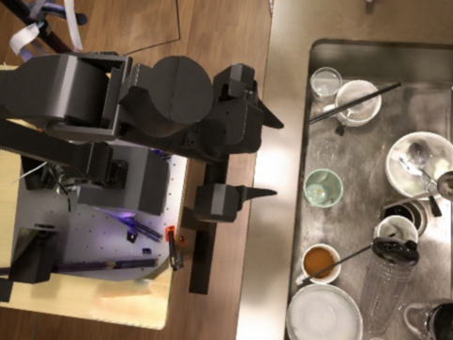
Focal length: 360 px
[request] 5 centimeters of clearance, enough for the small glass at pixel x=331, y=77? Answer in JSON.
[reply] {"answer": false}
[request] Estimate how far the clear jar at pixel x=414, y=311 lies from the small glass at pixel x=331, y=77 in the physical scene. (in centimetres) Roughly is fine. Answer in JSON.
[reply] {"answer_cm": 57}
